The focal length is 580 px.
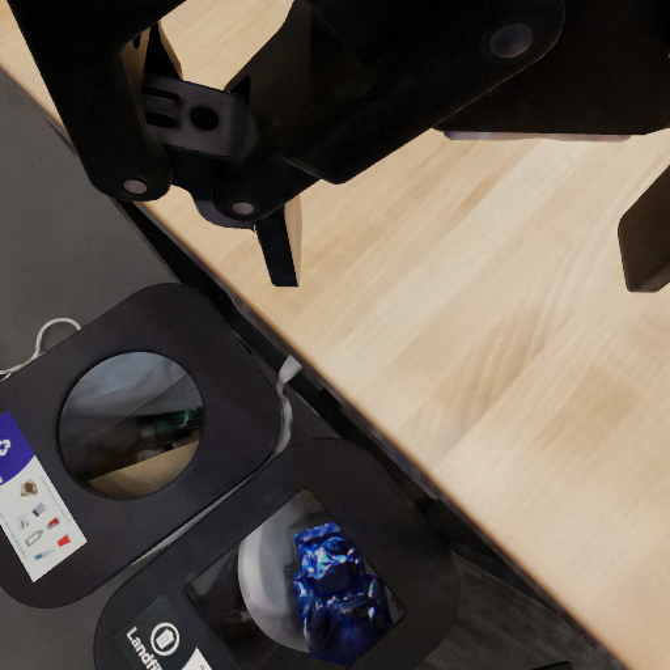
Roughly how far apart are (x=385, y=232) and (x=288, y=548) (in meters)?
0.668

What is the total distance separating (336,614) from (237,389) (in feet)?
1.059

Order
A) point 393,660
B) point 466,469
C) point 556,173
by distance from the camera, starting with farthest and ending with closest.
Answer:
1. point 393,660
2. point 556,173
3. point 466,469

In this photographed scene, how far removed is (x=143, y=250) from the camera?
140.4 cm

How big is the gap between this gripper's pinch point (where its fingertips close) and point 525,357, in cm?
15.6

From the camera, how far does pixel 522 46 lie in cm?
6.6

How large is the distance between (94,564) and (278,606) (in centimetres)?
26.7

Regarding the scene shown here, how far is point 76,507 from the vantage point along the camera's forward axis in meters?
0.723

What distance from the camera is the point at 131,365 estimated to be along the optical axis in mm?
924

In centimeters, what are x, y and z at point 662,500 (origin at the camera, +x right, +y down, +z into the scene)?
(16.2, 8.2, 28.6)

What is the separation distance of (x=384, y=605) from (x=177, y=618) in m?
0.266

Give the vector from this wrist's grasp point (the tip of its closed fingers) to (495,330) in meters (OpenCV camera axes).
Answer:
(0.052, 0.014, 0.142)

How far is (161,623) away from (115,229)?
1.002 m

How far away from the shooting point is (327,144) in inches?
3.30

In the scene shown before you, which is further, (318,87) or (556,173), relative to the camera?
(556,173)

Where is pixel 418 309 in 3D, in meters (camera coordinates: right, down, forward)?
(0.045, -0.014, 0.312)

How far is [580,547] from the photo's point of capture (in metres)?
0.281

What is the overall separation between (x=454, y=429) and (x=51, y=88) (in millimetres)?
251

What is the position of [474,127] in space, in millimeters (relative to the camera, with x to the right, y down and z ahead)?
(22, -32, 91)

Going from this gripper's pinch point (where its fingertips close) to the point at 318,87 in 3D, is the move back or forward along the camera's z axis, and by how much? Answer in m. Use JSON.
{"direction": "back", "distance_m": 0.078}

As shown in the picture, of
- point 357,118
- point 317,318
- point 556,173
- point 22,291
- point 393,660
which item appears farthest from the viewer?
point 22,291

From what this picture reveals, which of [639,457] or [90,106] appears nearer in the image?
[90,106]

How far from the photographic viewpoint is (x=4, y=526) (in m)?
0.717

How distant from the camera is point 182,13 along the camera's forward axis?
362 millimetres

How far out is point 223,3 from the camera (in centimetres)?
36.4

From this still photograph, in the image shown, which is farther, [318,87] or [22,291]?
[22,291]

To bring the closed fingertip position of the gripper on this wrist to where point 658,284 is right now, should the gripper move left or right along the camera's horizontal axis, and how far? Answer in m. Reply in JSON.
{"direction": "right", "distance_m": 0.046}
